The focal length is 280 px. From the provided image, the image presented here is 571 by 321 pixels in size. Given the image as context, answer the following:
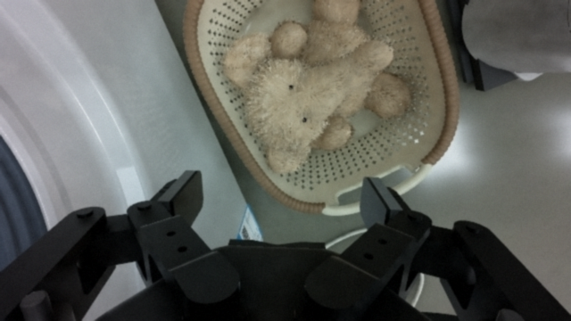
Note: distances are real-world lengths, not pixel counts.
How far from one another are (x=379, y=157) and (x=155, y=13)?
0.35 meters

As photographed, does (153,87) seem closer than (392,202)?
No

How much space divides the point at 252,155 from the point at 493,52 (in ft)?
1.10

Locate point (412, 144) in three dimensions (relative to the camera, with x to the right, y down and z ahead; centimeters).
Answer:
(16.1, -2.0, 35.9)

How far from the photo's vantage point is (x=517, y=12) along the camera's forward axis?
305 millimetres

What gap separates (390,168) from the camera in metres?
0.35

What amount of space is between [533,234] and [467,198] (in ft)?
0.51

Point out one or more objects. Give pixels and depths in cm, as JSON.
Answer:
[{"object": "plush toy", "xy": [276, 71], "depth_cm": 30.7}]

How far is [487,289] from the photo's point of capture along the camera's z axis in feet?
0.26

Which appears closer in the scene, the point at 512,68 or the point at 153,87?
the point at 153,87

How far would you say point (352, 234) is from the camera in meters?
0.53

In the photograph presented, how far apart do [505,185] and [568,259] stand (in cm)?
22.1

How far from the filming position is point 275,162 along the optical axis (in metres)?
0.34

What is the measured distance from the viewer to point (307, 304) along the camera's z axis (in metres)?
0.06

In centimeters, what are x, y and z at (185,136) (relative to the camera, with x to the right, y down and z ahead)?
(-12.0, -2.8, 33.8)

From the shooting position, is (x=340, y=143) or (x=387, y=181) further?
(x=387, y=181)

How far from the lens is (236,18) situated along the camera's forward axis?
374 mm

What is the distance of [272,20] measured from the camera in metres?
0.41
